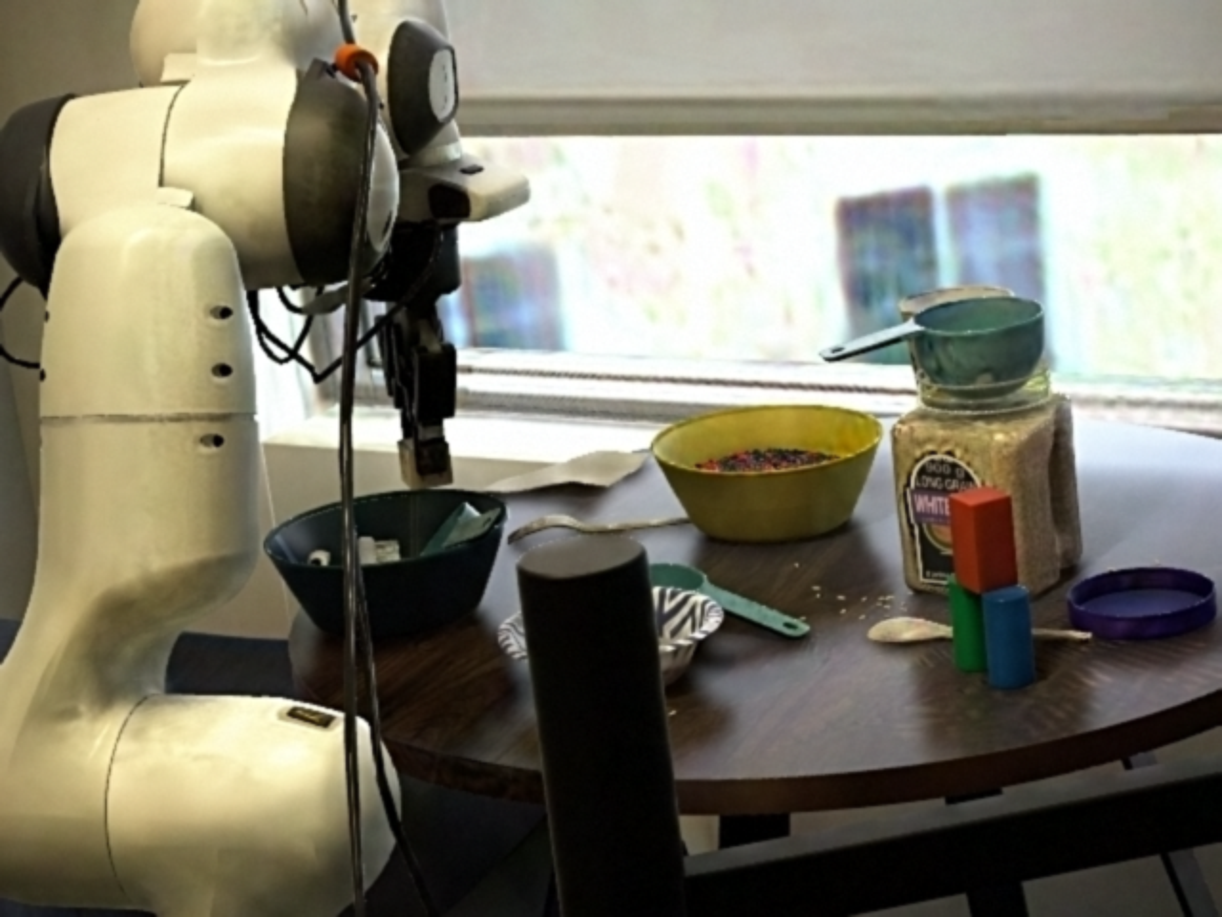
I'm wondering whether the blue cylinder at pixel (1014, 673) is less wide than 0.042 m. yes
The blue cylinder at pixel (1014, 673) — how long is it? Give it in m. 0.06 m
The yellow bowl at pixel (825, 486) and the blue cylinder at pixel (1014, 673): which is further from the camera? the yellow bowl
